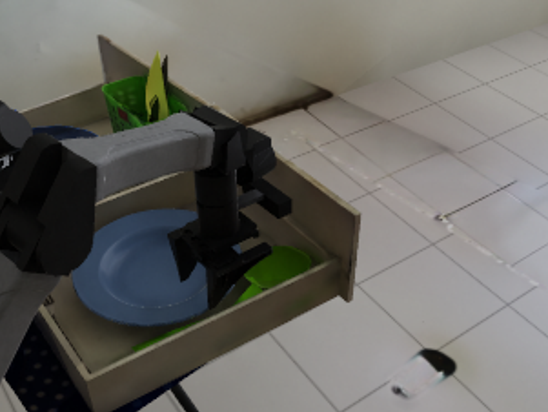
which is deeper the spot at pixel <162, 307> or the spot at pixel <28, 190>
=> My answer is the spot at pixel <162, 307>.
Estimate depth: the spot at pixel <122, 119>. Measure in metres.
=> Roughly 1.297 m from the viewpoint.
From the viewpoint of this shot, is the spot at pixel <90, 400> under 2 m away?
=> Yep.
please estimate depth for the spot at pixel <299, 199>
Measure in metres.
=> Approximately 1.107 m.
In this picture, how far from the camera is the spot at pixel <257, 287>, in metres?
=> Maybe 1.100 m.
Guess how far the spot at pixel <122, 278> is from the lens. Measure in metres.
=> Its depth is about 1.137 m.
